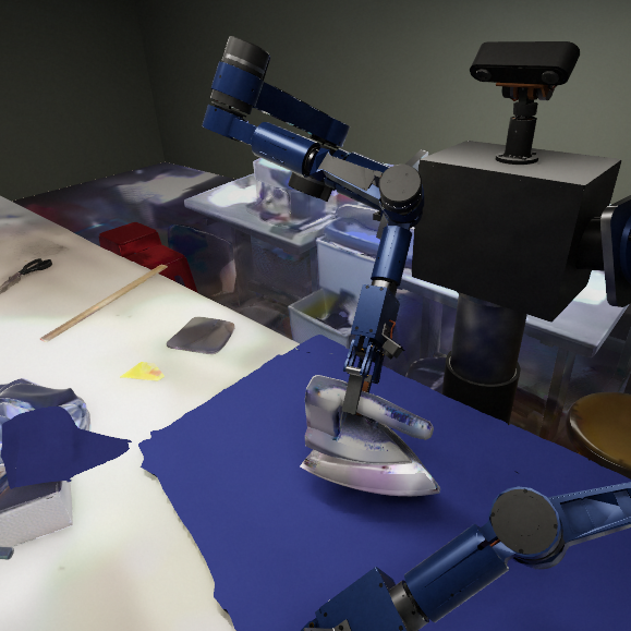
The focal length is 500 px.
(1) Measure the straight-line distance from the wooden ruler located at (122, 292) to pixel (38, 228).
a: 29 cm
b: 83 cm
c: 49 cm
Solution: b
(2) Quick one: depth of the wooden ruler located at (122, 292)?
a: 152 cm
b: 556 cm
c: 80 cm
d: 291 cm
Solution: a
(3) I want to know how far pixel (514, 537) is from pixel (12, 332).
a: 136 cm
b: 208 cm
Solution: a
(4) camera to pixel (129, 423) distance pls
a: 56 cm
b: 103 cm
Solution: b
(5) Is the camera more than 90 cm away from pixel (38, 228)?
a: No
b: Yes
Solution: b
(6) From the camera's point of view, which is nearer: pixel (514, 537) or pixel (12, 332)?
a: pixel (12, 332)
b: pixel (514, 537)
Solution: b
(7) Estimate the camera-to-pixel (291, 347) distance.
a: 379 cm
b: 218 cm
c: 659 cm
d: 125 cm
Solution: d
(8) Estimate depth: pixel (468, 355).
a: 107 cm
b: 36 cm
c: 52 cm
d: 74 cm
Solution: a
